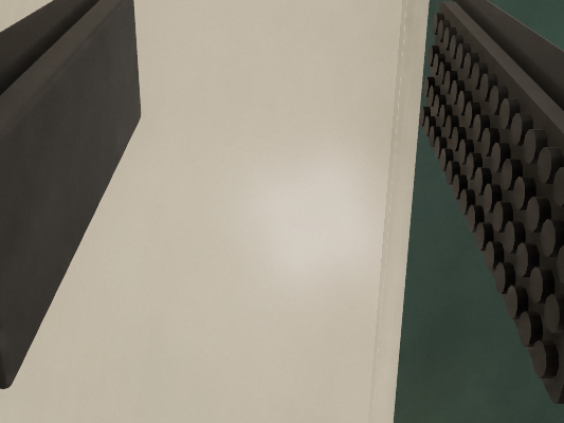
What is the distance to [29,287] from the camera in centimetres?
6.2

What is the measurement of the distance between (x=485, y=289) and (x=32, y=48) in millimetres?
1039

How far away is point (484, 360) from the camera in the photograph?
1086 mm

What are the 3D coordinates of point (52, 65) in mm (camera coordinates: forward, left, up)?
(70, 23, 15)

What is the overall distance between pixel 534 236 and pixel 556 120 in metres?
0.011

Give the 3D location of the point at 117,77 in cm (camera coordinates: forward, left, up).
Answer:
(9.4, 2.2, 1.8)

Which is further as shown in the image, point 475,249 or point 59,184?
point 475,249

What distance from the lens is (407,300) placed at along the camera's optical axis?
105.1 centimetres

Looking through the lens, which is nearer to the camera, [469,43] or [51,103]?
[51,103]

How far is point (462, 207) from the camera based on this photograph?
0.085m

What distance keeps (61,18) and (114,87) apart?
0.041 ft

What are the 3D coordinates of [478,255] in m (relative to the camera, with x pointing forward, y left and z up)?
(1.031, -0.290, -0.065)

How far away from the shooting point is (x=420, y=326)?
41.91 inches

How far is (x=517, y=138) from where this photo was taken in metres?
0.066

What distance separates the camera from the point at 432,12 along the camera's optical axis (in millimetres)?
922

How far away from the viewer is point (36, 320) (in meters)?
0.064

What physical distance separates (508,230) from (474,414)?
1.132 meters

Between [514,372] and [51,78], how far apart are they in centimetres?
112.9

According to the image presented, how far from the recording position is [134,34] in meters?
0.105

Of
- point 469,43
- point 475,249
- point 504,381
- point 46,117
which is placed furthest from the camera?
point 504,381

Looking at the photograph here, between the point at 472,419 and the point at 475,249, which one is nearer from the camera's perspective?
the point at 475,249

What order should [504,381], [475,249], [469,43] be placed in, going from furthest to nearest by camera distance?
[504,381] → [475,249] → [469,43]
